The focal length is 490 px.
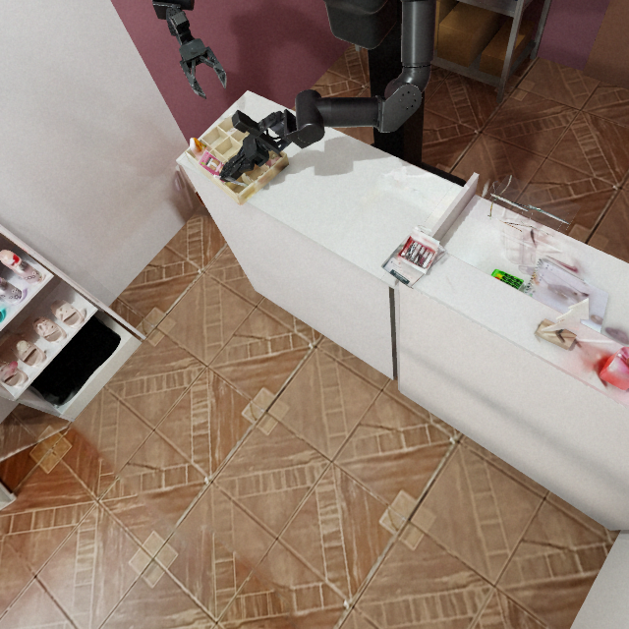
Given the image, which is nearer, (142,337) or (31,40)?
(31,40)

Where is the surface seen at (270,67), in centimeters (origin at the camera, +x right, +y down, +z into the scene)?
(-24.6, -139.0, 275.4)

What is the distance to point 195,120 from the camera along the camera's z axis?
2.511 metres

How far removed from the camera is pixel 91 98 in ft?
6.604

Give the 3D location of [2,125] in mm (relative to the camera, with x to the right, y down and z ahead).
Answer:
(-1142, -692, 1793)

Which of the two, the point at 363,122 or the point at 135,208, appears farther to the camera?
the point at 135,208

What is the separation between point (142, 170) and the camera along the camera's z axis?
94.61 inches

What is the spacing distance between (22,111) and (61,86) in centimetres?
17.9

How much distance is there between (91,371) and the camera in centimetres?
240.0

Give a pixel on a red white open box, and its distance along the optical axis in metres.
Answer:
(433,245), 1.243 metres

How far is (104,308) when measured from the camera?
7.289ft

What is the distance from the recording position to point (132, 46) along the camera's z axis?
2037 millimetres

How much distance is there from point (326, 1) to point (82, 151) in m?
1.257

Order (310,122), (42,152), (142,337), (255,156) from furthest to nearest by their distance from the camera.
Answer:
(142,337), (42,152), (255,156), (310,122)

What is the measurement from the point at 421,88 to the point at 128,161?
5.052 feet

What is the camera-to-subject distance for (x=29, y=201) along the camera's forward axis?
6.647ft

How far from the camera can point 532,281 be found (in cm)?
130.1

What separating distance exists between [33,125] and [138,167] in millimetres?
541
